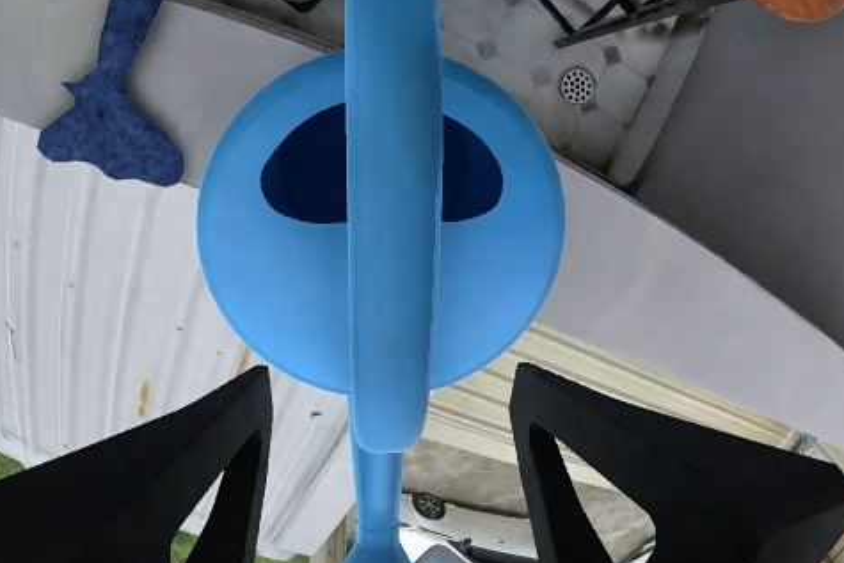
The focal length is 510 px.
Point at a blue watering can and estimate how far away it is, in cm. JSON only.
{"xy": [382, 253], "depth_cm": 10.9}
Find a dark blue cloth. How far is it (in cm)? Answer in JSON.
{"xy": [91, 123], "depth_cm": 26.2}
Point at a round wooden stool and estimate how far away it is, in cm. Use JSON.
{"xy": [820, 2], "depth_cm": 31.3}
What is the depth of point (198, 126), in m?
0.27
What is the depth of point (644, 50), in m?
0.98
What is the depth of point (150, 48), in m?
0.25
